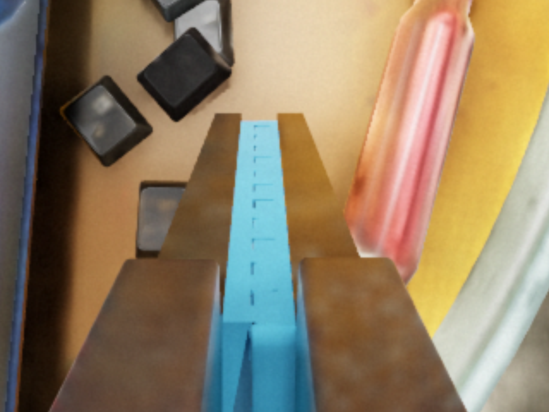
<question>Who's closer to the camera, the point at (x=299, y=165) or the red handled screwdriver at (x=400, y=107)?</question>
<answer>the point at (x=299, y=165)</answer>
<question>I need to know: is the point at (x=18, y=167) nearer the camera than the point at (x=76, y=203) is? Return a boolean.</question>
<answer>true</answer>
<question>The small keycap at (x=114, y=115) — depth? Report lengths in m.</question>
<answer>0.105 meters</answer>
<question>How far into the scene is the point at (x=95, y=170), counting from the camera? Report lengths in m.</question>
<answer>0.106 meters</answer>
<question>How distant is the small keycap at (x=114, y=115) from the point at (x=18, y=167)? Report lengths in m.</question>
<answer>0.028 meters</answer>
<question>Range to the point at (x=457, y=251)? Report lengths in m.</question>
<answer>0.106 meters</answer>
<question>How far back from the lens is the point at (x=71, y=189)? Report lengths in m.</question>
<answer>0.105 meters</answer>
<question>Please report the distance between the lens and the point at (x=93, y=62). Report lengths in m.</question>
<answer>0.109 meters</answer>
